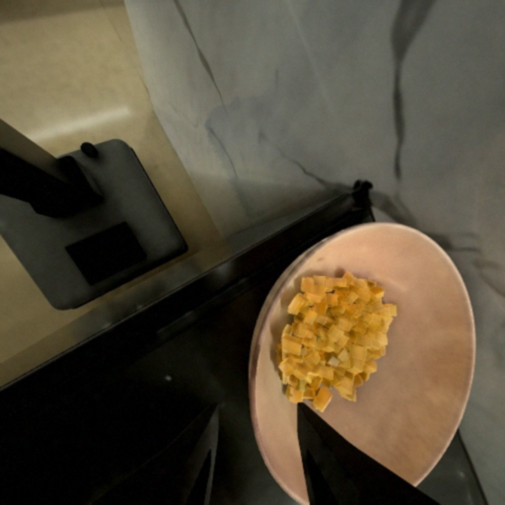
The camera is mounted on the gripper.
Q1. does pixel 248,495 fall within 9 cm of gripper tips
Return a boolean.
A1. False

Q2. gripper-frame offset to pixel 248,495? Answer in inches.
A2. 0.2 to the left, 4.7 down and 2.6 forward

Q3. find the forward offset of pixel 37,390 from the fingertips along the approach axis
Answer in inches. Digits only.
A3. 1.5

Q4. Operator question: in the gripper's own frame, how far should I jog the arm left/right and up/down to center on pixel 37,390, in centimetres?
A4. 13.9 to the left and 1.6 down

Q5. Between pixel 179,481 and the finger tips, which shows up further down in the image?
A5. Pixel 179,481

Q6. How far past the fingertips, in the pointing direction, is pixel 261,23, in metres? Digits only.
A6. 0.105

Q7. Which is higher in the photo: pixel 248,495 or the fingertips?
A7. The fingertips

